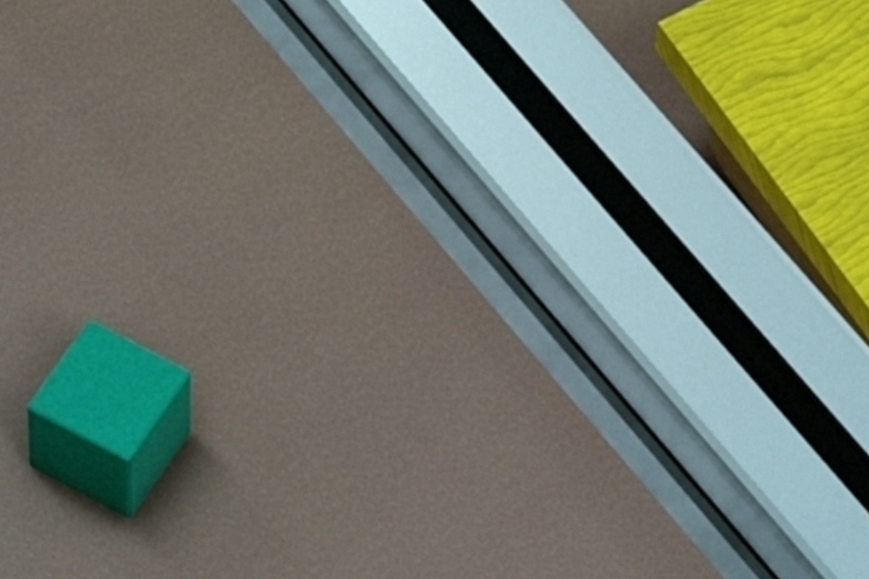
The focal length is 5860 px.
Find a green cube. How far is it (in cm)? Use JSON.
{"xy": [141, 398], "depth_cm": 240.5}
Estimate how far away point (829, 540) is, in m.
1.104
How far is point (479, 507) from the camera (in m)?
2.444
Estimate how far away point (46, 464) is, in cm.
243.1
